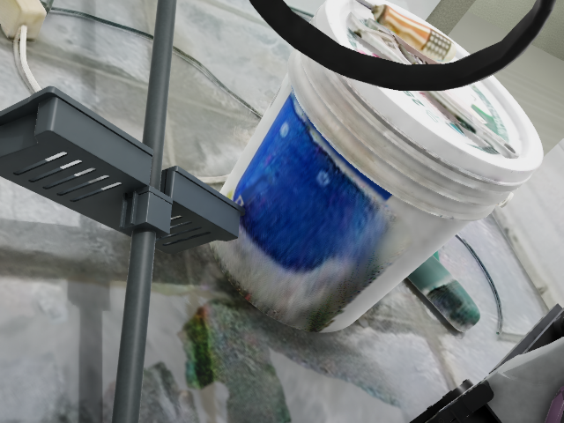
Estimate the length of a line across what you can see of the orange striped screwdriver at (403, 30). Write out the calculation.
True size: about 2.6 cm
Edge pixels: (399, 37), (411, 18)
Size in pixels = sqrt((411 - 399)^2 + (37 - 18)^2) = 22 px
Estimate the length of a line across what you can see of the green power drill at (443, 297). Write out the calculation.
True size: about 5.5 cm
Edge pixels: (434, 306), (460, 283)
Size in pixels = sqrt((460 - 434)^2 + (306 - 283)^2) = 35 px
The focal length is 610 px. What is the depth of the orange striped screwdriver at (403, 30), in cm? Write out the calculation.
Depth = focal length * true size / size in pixels = 610 * 2.6 / 22 = 72.1 cm
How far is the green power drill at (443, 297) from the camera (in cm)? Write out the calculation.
Depth = focal length * true size / size in pixels = 610 * 5.5 / 35 = 95.9 cm
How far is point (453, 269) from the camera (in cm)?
111.2
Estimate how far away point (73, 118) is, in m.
0.535
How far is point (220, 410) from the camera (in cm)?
65.9
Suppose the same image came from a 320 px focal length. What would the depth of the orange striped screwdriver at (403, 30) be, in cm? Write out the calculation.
Depth = focal length * true size / size in pixels = 320 * 2.6 / 22 = 37.8 cm
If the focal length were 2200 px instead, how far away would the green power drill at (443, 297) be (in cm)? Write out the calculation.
Depth = focal length * true size / size in pixels = 2200 * 5.5 / 35 = 345.7 cm
